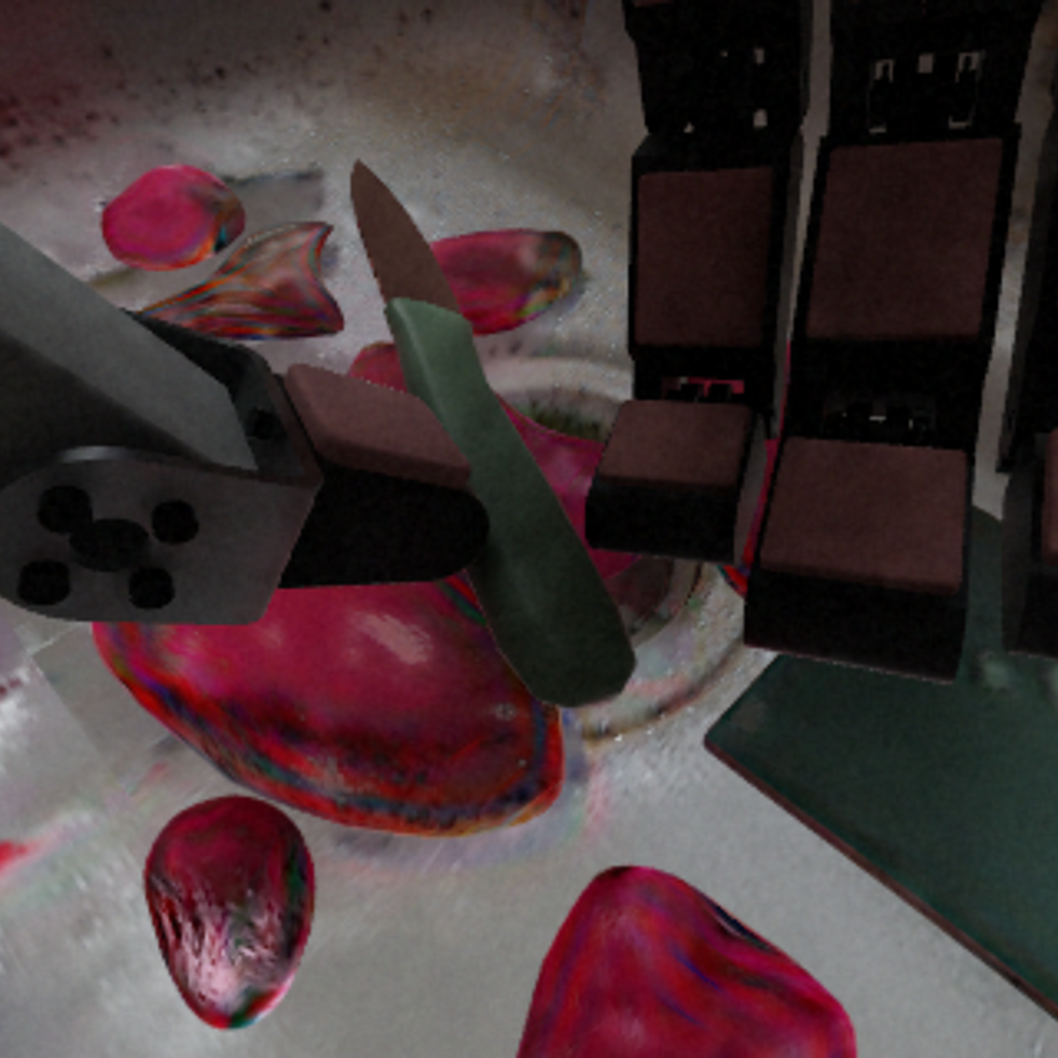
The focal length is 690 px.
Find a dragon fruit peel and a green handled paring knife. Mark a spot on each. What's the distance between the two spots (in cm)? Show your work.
Dragon fruit peel: pixel (229, 857), depth ≈ 11.5 cm
Green handled paring knife: pixel (537, 570), depth ≈ 9.8 cm
Difference in the image plane ≈ 7.3 cm
Depth difference = 11.5 - 9.8 = 1.7 cm
Total distance = √(difference in the image plane² + depth difference²) = √(7.3² + 1.7²) = 7.5 cm
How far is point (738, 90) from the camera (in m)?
0.119
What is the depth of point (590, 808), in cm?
13.1
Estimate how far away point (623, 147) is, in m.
0.229
